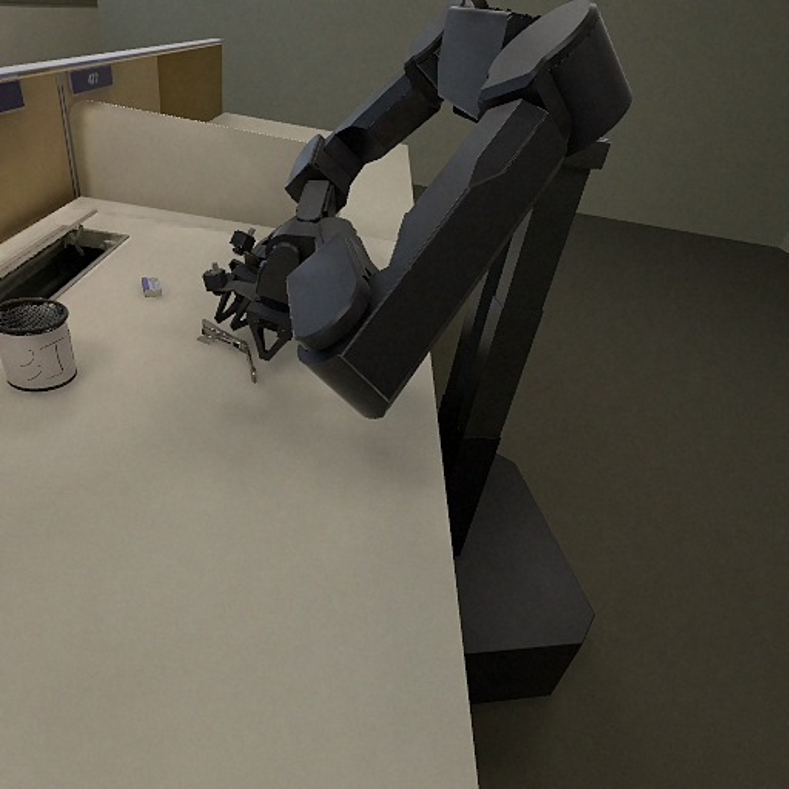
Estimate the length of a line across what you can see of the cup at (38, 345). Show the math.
Physical size ≈ 12.6 cm
Endpoints: (38, 297), (38, 391)
Size in the image = 391 − 297 = 94 px
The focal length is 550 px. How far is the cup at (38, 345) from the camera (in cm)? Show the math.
Distance from the camera = focal length × physical size / size in the image = 550 × 12.6 / 94 = 73.7 cm
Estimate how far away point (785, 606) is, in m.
1.64
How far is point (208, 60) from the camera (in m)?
2.19
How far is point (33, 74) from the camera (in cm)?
112.8
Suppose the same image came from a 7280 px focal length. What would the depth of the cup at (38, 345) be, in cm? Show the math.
Distance from the camera = focal length × physical size / size in the image = 7280 × 12.6 / 94 = 975.8 cm
